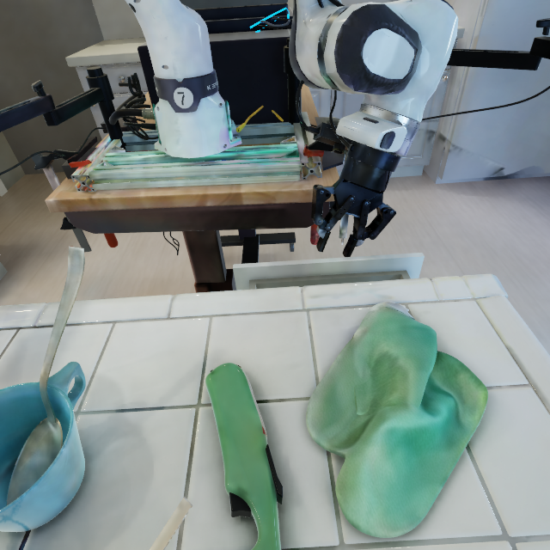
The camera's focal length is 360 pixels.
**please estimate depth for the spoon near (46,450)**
28.1 cm

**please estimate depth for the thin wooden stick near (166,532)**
17.7 cm

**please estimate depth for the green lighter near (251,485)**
25.6 cm

